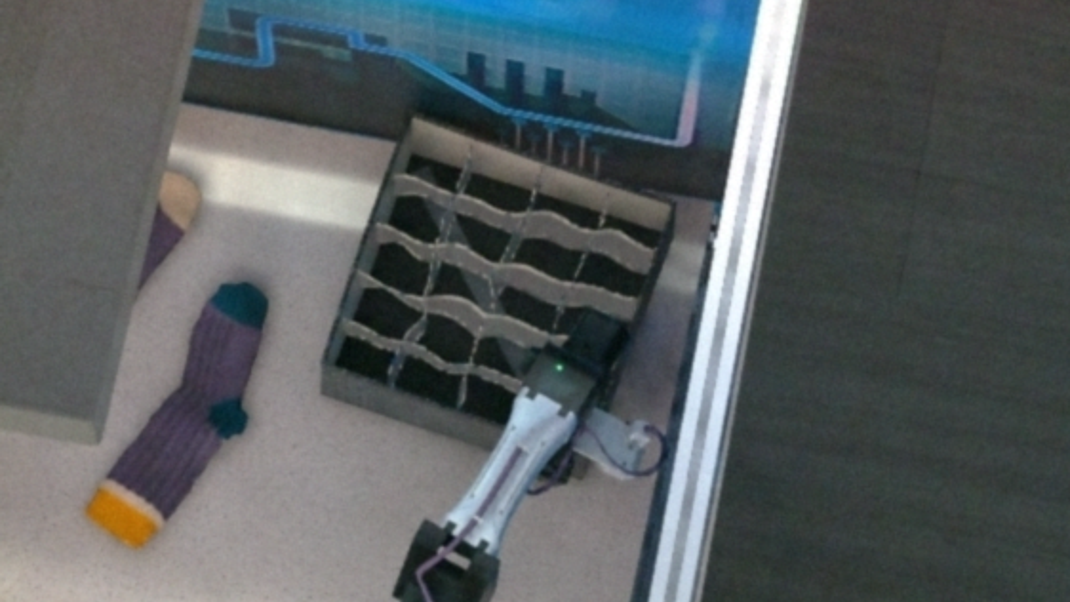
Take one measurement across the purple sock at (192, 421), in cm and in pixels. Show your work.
Physical size ≈ 32.1 cm
Opposite edges: (123, 540), (265, 297)
Size in pixels = √((265 − 123)² + (540 − 297)²) = 281 px
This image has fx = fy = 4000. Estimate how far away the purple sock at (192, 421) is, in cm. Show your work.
Distance = focal length × physical size ÷ size in pixels = 4000 × 32.1 ÷ 281 = 456.9 cm
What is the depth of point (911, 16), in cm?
553.1
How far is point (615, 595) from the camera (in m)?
4.45
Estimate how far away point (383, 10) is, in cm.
424.0
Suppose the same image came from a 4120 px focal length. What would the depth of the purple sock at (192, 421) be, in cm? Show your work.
Distance = focal length × physical size ÷ size in pixels = 4120 × 32.1 ÷ 281 = 470.6 cm
